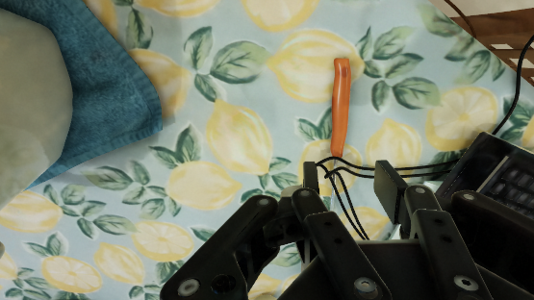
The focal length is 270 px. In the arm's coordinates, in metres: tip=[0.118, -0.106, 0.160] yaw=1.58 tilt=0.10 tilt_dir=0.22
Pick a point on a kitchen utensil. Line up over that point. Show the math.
Kitchen utensil: pixel (340, 101)
Going straight down, the gripper lands at: (320, 109)
Error right in the image ≈ 0.018 m
Error up in the image ≈ 0.011 m
Image right, in the arm's axes = (cos(yaw), sin(yaw)) = (cos(1.58), sin(1.58)) = (-0.009, 1.000)
Image up, in the arm's axes = (-sin(yaw), cos(yaw)) = (-1.000, -0.009)
Move = error right · image right + error up · image up = 0.018 · (-0.009, 1.000) + 0.011 · (-1.000, -0.009) = (-0.011, 0.018) m
Target = tip + move = (0.118, -0.106) + (-0.011, 0.018) = (0.107, -0.088) m
Distance to move = √((-0.011)² + 0.018²) = 0.021 m
Lined up to begin with (within 0.02 m)? 0.021 ≥ 0.02, so no
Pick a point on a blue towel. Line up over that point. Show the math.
Blue towel: pixel (131, 104)
Going straight down, the gripper lands at: (320, 109)
Error right in the image ≈ -0.190 m
Error up in the image ≈ 0.013 m
Image right, in the arm's axes = (cos(yaw), sin(yaw)) = (cos(1.58), sin(1.58)) = (-0.009, 1.000)
Image up, in the arm's axes = (-sin(yaw), cos(yaw)) = (-1.000, -0.009)
Move = error right · image right + error up · image up = -0.190 · (-0.009, 1.000) + 0.013 · (-1.000, -0.009) = (-0.011, -0.190) m
Target = tip + move = (0.118, -0.106) + (-0.011, -0.190) = (0.107, -0.296) m
Distance to move = √((-0.011)² + (-0.190)²) = 0.190 m
Lined up to begin with (within 0.02 m)? 0.190 ≥ 0.02, so no
